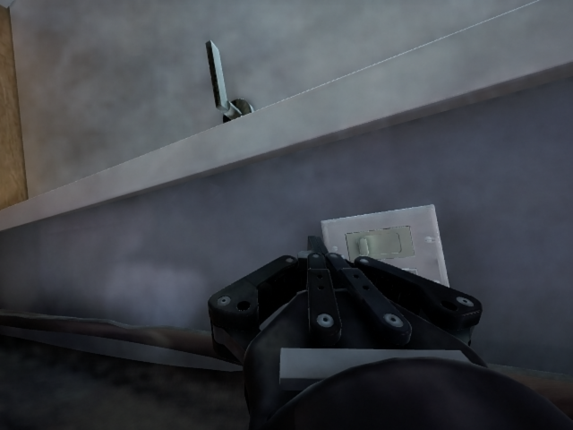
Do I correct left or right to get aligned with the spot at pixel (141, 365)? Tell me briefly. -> Confirmed: left.
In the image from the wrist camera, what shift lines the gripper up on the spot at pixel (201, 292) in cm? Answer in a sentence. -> Adjust 16.2 centimeters to the left and 12.6 centimeters down.
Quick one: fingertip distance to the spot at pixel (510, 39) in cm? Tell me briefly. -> About 24.0 centimeters straight-line.
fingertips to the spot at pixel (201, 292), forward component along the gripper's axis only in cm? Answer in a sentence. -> The spot at pixel (201, 292) is 9.8 centimeters ahead.
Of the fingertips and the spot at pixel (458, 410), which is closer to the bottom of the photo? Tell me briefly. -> The spot at pixel (458, 410) is closer to the bottom edge than the fingertips.
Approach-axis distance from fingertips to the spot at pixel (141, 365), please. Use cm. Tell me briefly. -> 10.3 centimeters from the fingertips.
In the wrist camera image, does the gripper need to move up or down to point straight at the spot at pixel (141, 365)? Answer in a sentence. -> The answer is down.
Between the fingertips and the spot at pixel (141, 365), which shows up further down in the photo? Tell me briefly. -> In the photo, the spot at pixel (141, 365) appears further down.
